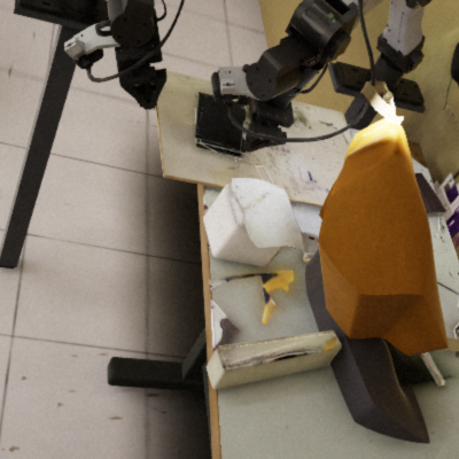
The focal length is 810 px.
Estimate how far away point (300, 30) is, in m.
1.180
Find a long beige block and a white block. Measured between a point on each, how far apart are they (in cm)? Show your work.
Long beige block: at (281, 358), depth ≈ 107.2 cm
White block: at (227, 215), depth ≈ 117.7 cm
Gap in the image plane ≈ 20.7 cm
Depth gap = 117.7 − 107.2 = 10.5 cm
Total distance = √(gap in the image plane² + depth gap²) = √(20.7² + 10.5²) = 23.2 cm
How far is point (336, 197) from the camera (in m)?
1.083
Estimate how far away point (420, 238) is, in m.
1.102
